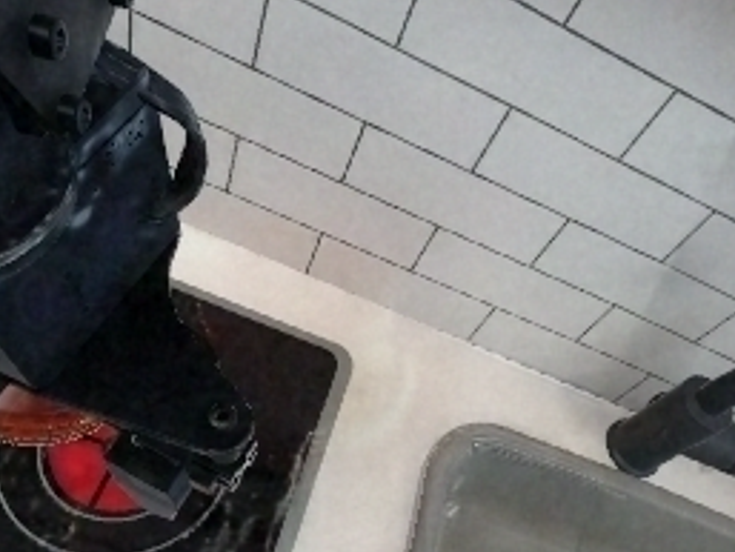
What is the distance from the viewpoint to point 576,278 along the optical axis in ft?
1.080

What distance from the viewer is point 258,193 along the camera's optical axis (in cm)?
34.5

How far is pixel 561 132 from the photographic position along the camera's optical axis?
0.273 m

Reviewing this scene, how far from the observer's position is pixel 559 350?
1.222ft

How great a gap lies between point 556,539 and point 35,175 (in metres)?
0.372

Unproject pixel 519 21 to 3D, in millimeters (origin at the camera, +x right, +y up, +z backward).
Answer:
(55, 89, -247)

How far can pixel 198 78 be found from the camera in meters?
0.305

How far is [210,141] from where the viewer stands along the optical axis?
0.329 metres

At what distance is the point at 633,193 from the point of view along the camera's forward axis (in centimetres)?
28.4

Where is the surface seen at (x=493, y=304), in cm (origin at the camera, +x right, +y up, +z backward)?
(6.8, -1.6, -35.9)

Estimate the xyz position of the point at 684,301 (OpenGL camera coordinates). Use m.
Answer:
(0.157, -0.013, -0.320)

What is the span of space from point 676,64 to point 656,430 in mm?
192

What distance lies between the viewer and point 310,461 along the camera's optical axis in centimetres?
31.3

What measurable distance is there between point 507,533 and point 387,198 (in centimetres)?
21.3

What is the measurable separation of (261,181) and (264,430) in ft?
0.387

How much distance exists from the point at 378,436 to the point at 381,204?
0.114m

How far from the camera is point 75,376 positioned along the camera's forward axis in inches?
5.38
